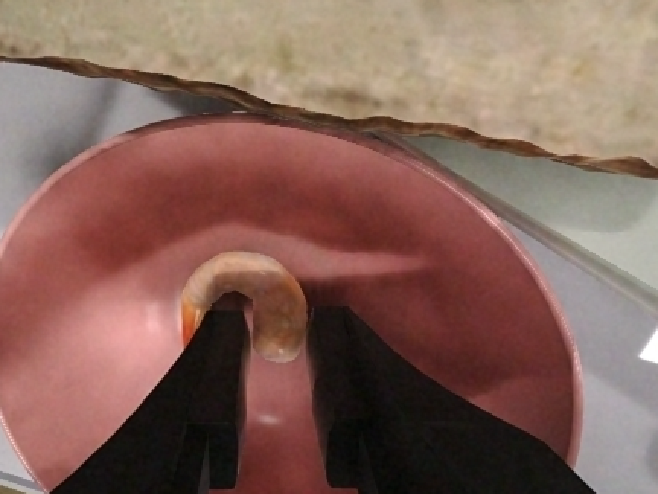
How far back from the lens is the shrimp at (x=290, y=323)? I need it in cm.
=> The z-distance from the camera to the shrimp at (x=290, y=323) is 10.8 cm.
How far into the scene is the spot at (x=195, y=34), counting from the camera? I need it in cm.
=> Seen from the camera, the spot at (x=195, y=34) lies at a depth of 3.6 cm.
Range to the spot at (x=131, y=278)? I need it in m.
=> From the viewpoint of this photo, the spot at (x=131, y=278) is 0.110 m away.
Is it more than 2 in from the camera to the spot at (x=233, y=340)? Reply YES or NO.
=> YES
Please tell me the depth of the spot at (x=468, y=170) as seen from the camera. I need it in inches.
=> The spot at (x=468, y=170) appears at a camera distance of 2.4 in.
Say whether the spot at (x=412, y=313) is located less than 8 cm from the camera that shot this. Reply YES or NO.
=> NO
